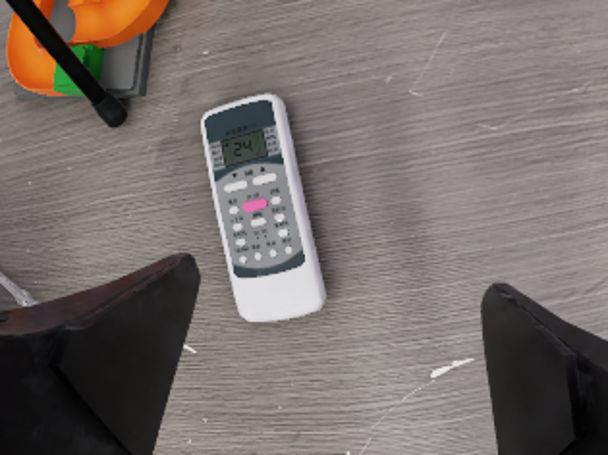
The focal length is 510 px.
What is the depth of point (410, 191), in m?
0.30
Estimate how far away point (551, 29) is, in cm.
30.0
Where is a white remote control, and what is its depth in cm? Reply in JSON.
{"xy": [276, 251], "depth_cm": 28.9}
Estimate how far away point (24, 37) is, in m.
0.34
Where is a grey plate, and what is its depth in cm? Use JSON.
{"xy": [122, 81], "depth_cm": 31.9}
